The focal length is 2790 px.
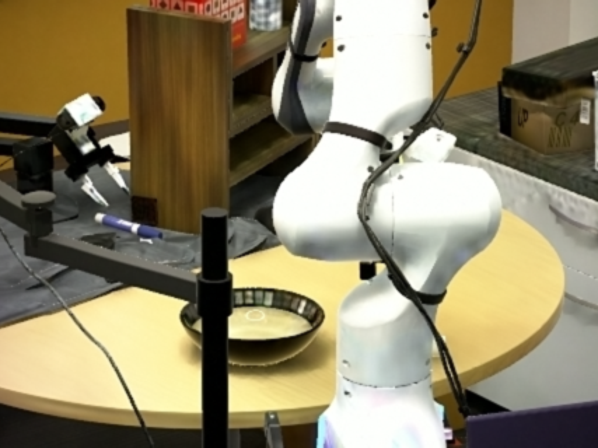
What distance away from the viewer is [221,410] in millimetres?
2912

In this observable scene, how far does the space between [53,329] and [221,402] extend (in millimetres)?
1106

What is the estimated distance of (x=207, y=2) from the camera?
13.942 ft

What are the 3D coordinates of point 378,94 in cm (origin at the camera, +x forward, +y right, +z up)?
(309.4, 8.8, 14.4)

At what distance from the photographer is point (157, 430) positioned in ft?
17.69

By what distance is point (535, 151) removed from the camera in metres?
5.20

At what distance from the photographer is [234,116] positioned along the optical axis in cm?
428.9

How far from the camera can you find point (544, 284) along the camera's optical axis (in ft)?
13.58

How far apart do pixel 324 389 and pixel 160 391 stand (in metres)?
0.22

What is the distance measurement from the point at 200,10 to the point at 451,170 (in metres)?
1.19

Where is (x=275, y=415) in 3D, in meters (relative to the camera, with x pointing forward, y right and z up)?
(3.444, -0.029, -0.236)

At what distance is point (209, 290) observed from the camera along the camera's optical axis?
2.86 metres

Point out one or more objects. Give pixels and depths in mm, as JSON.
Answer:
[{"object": "purple-blue marker", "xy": [140, 231], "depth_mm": 4322}]

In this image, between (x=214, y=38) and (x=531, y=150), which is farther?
(x=531, y=150)

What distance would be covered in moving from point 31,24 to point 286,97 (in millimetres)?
1764

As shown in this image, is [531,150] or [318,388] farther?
[531,150]

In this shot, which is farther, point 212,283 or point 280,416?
point 280,416

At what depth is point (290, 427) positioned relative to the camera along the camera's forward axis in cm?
528.5
